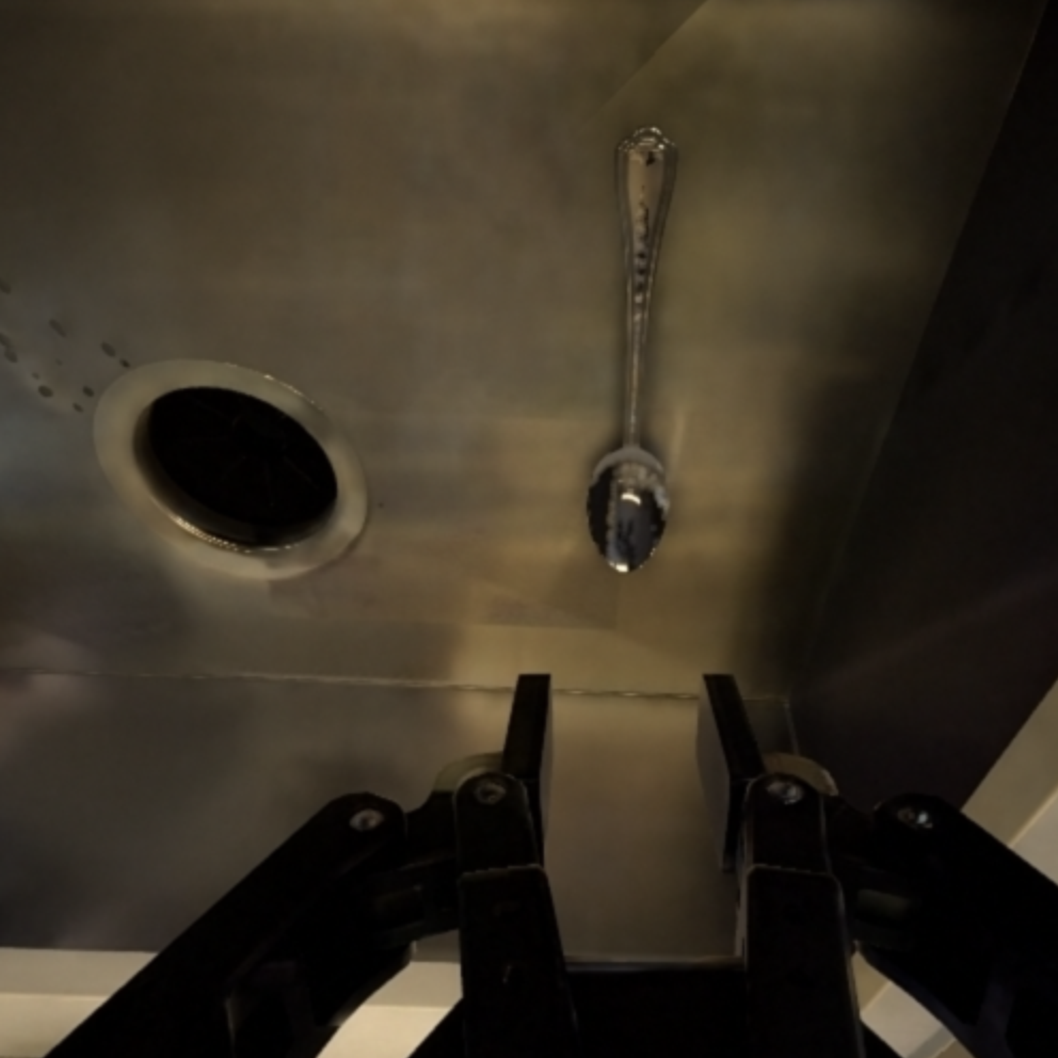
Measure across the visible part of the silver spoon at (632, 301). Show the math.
Actual size ≈ 17.2 cm
Opposite edges: (626, 573), (637, 128)
Apparent size = √((637 − 626)² + (573 − 128)²) = 445 px
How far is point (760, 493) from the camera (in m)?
0.338
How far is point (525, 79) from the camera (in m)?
0.233
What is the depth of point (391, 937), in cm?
12.0
